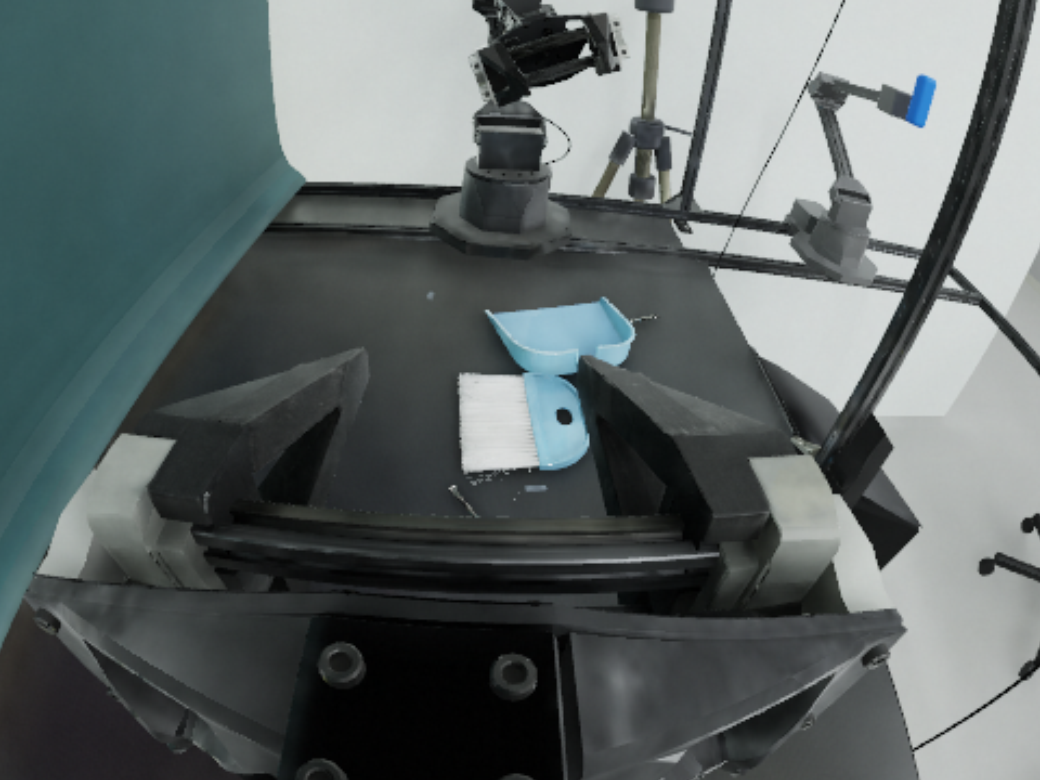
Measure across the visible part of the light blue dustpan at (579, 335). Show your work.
Physical span: about 14.9 cm
Endpoints: (505, 344), (634, 330)
Apparent span = sqrt((634 - 505)^2 + (344 - 330)^2) = 130 px
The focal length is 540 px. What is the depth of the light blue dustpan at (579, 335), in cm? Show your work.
Distance = focal length * physical span / apparent span = 540 * 14.9 / 130 = 61.9 cm
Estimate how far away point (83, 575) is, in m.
0.07
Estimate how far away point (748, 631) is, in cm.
5.9
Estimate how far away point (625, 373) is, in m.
0.14
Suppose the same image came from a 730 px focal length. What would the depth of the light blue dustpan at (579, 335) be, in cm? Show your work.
Distance = focal length * physical span / apparent span = 730 * 14.9 / 130 = 83.7 cm
